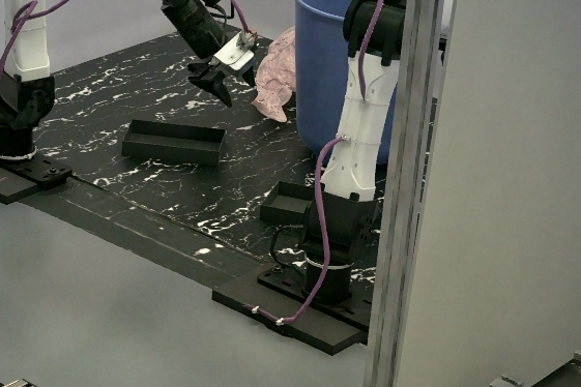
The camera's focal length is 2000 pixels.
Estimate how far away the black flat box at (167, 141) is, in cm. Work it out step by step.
Real size ≈ 16.4 cm
Opposite edges: (123, 136), (223, 148)
Size in pixels = √((223 − 123)² + (148 − 136)²) = 101 px
Depth = focal length × real size / size in pixels = 2000 × 16.4 / 101 = 324.8 cm
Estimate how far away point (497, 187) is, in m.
2.440
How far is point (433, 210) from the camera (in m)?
2.274
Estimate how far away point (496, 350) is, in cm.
258.3
